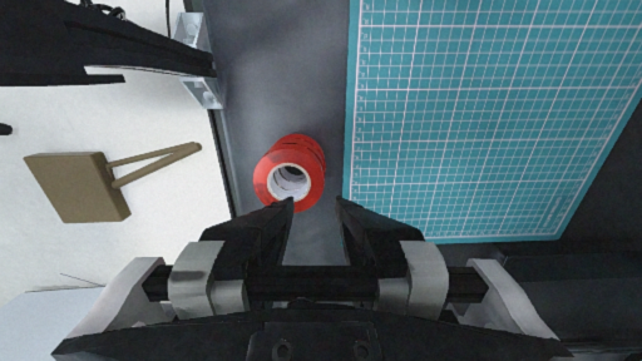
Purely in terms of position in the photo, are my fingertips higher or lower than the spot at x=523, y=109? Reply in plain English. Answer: In the photo, the fingertips appear lower than the spot at x=523, y=109.
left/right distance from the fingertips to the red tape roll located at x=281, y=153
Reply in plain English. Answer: The lateral shift required before the jaws line up with the red tape roll located at x=281, y=153 is 2.8 cm to the left.
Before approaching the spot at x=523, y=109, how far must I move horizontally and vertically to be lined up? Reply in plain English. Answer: Lining up the fingers on the spot at x=523, y=109 means moving them 21.0 cm to the right and 5.6 cm up.
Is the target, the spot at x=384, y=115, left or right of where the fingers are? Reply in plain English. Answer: Measured against the claw, the spot at x=384, y=115 lies right.
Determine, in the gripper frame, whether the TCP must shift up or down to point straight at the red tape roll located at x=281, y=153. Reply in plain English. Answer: In the gripper's frame, the vertical direction toward the red tape roll located at x=281, y=153 is up.
